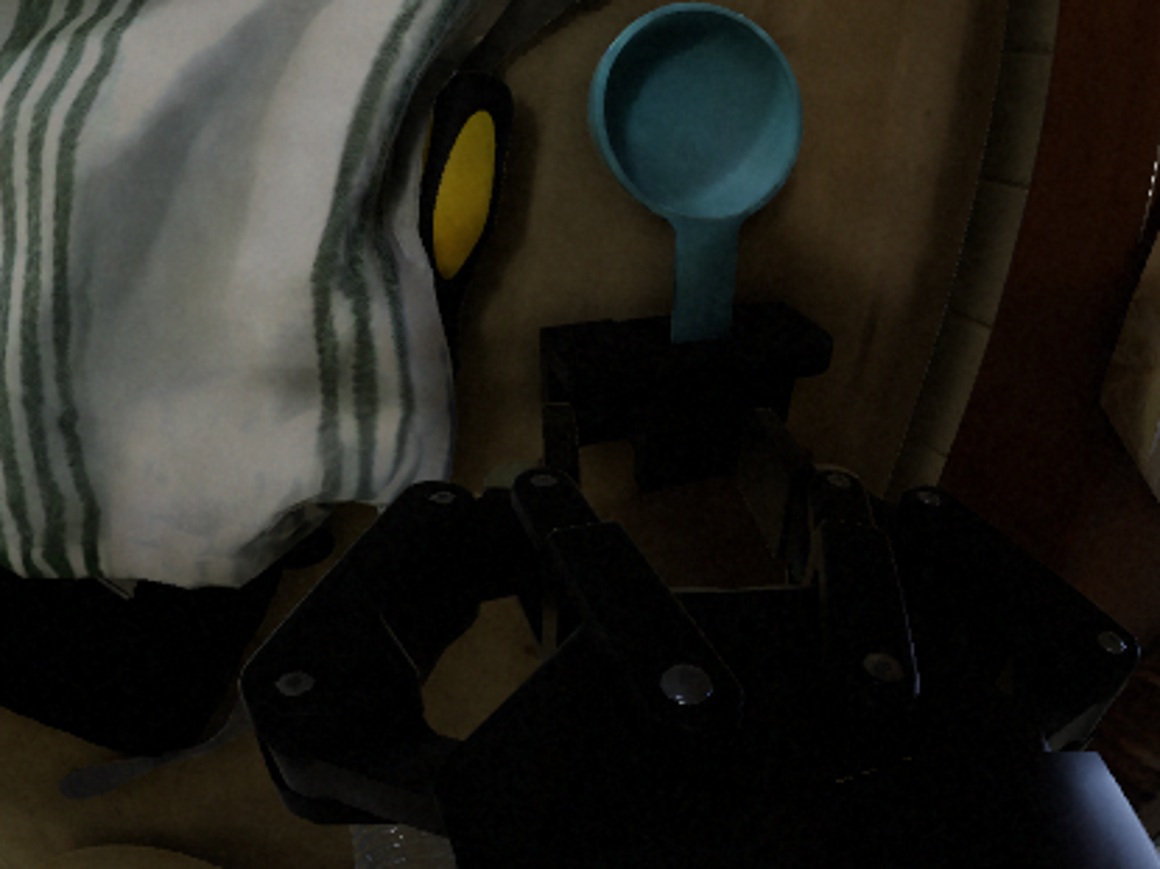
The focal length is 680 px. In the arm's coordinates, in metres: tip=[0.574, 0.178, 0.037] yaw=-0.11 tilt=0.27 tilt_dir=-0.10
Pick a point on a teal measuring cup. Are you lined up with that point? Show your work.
Teal measuring cup: pixel (689, 121)
Where the gripper would land: (608, 387)
Error right in the picture ≈ 0.043 m
Error up in the picture ≈ 0.080 m
Picture right, in the arm's axes = (cos(yaw), sin(yaw)) = (cos(-0.11), sin(-0.11)) = (0.994, -0.110)
Picture up, in the arm's axes = (-sin(yaw), cos(yaw)) = (0.110, 0.994)
Move = error right × picture right + error up × picture up = 0.043 × (0.994, -0.110) + 0.080 × (0.110, 0.994) = (0.052, 0.075) m
New position = tip + move = (0.574, 0.178) + (0.052, 0.075) = (0.626, 0.253) m
Distance to move = √(0.052² + 0.075²) = 0.091 m
Lined up (within 0.02 m)? 0.091 ≥ 0.02, so no
